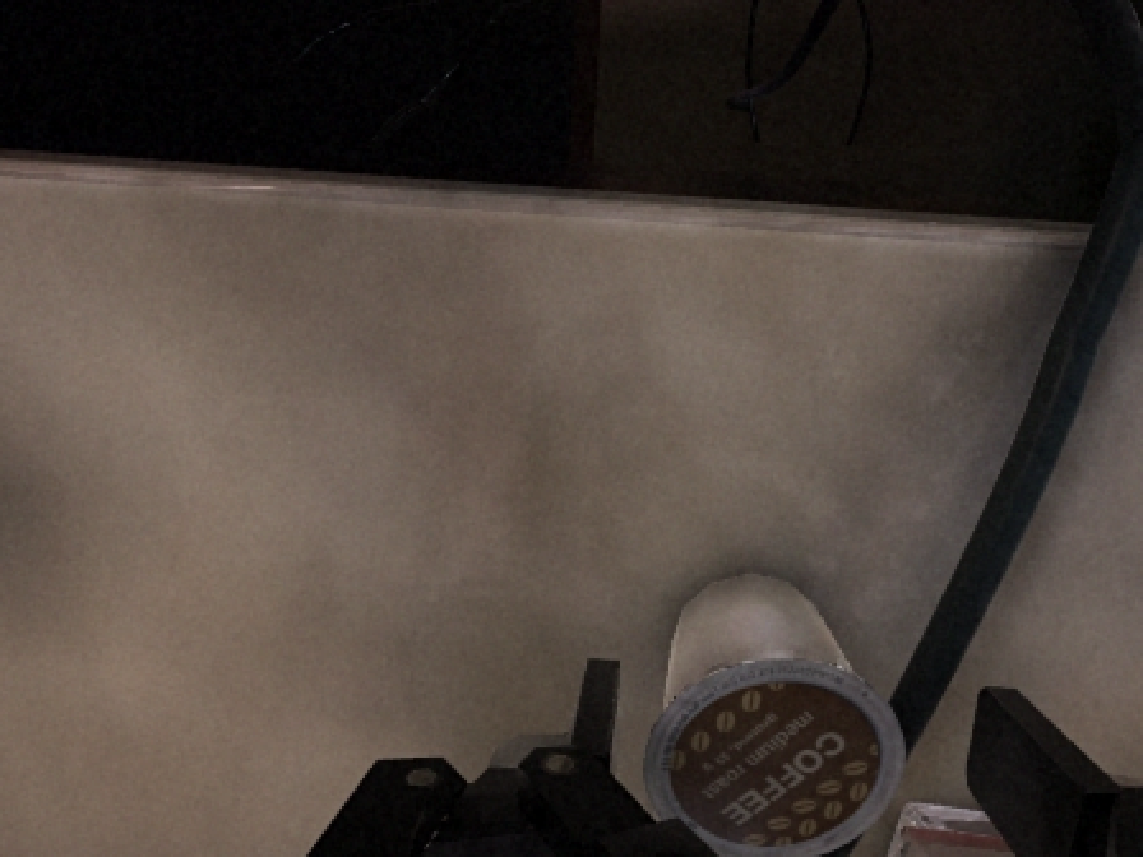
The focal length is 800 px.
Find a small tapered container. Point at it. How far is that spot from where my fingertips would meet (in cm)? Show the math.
Where the fingertips would meet: at (784, 705), depth ≈ 16.6 cm
Small tapered container: at (751, 774), depth ≈ 15.3 cm
Forward = object depth - fingertip depth = 15.3 - 16.6 = -1.3 cm
Right of the fingertips ≈ -0.9 cm
Down from the fingertips ≈ 1.0 cm
Distance = √(forward² + right² + down²) = √((-1.3)² + (-0.9)² + 1.0²) = 1.9 cm
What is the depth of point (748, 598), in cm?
17.4
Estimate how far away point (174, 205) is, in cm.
16.0
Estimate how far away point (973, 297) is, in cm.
16.0
